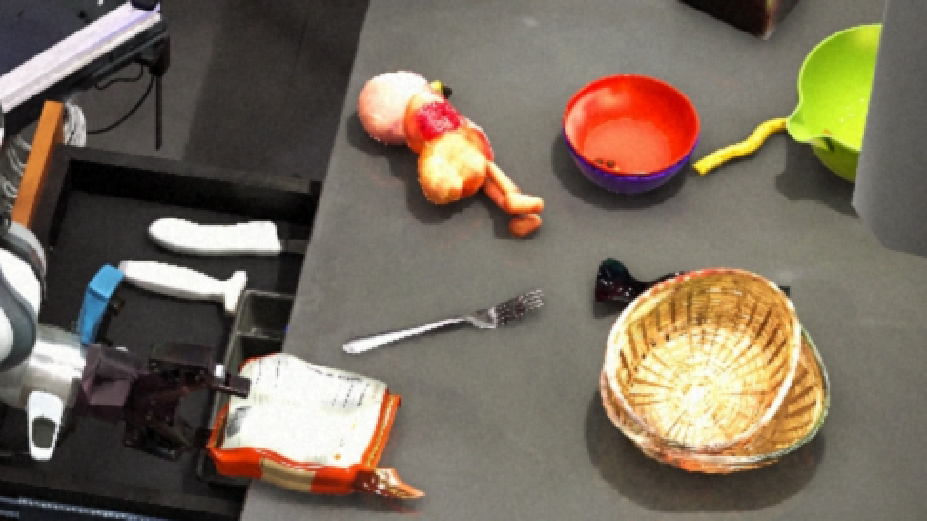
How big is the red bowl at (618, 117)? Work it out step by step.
True span: about 13.8 cm
Edges: (564, 125), (700, 125)
Apparent span = 700 - 564 = 136 px
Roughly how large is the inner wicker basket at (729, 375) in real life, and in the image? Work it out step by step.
True span: about 18.9 cm
Edges: (605, 362), (796, 362)
Apparent span = 796 - 605 = 191 px
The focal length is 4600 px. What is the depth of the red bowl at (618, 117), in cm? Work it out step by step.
Depth = focal length * true span / apparent span = 4600 * 13.8 / 136 = 466.8 cm
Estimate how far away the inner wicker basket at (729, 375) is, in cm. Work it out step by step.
Depth = focal length * true span / apparent span = 4600 * 18.9 / 191 = 455.2 cm
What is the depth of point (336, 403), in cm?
449.3
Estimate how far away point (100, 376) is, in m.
4.454
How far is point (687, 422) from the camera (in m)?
4.507
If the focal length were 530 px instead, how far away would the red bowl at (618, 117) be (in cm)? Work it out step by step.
Depth = focal length * true span / apparent span = 530 * 13.8 / 136 = 53.8 cm
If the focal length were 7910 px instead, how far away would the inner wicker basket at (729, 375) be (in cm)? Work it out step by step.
Depth = focal length * true span / apparent span = 7910 * 18.9 / 191 = 782.7 cm
